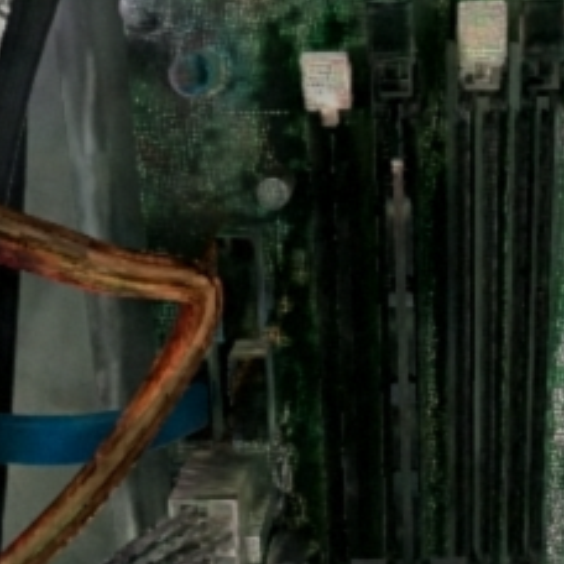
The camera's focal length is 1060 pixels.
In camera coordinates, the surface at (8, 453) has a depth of 142 mm.
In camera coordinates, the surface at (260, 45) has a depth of 163 mm.
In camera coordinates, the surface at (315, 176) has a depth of 163 mm.
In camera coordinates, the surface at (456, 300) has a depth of 164 mm.
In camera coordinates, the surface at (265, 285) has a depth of 173 mm.
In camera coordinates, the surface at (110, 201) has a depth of 179 mm.
